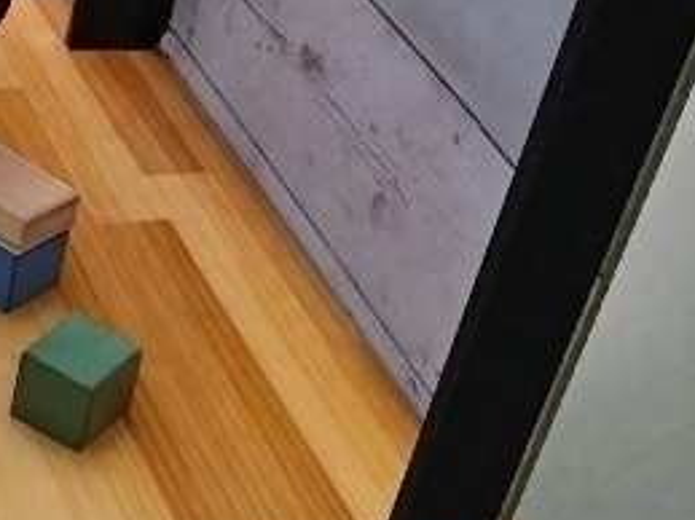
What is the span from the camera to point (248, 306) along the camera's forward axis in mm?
617

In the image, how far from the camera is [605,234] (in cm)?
46.2

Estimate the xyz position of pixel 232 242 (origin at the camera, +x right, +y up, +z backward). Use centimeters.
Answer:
(-4.8, 0.8, -64.9)

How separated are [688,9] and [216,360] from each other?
25.0 cm

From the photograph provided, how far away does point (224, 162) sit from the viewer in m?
0.70

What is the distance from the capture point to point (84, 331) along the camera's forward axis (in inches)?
21.17

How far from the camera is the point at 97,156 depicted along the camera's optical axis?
0.68 metres

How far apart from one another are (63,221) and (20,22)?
210 millimetres

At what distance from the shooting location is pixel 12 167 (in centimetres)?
57.8

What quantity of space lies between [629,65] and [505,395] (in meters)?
0.13

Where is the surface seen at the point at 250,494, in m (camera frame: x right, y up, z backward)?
(-0.032, -0.080, -0.536)

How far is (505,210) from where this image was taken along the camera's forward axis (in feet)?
1.45

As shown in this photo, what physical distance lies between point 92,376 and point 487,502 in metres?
0.14

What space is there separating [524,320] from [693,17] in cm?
11.2

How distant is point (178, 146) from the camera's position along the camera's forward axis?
698 millimetres

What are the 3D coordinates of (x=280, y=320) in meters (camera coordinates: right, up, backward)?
(-0.026, -0.024, -0.615)

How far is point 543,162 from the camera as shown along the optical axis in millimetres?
427
